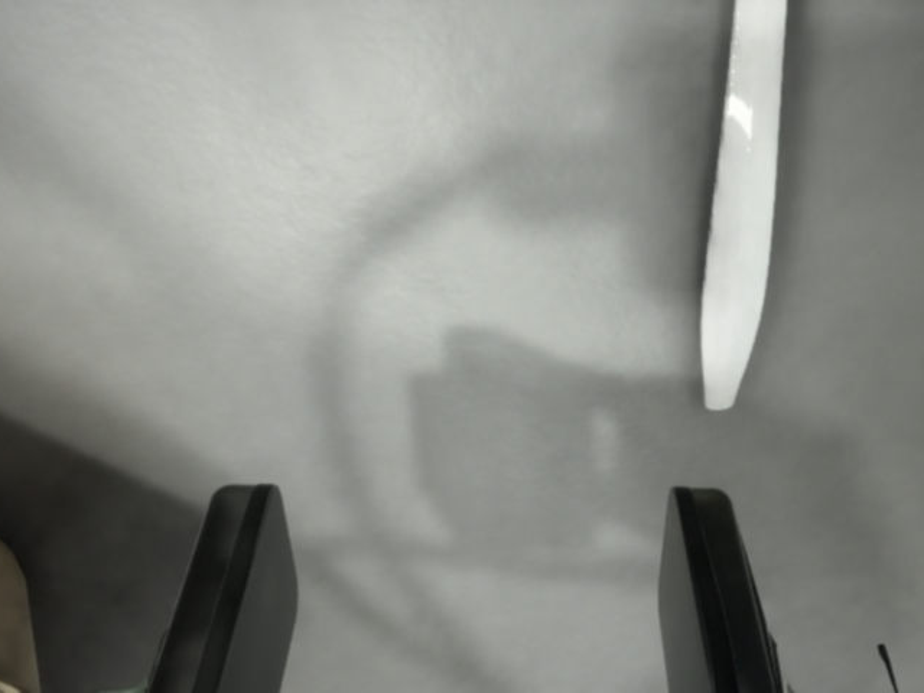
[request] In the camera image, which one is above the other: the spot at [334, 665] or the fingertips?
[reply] the fingertips
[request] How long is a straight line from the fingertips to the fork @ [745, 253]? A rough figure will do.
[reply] 6cm
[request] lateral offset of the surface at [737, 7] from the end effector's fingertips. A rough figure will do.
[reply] right by 3cm
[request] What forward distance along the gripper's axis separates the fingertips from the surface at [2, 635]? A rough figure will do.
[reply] 2cm
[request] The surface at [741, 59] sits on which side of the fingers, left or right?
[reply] right
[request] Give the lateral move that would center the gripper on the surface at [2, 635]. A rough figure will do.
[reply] left by 8cm
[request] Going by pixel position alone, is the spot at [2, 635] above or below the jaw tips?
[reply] below
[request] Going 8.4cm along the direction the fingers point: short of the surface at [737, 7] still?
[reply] no
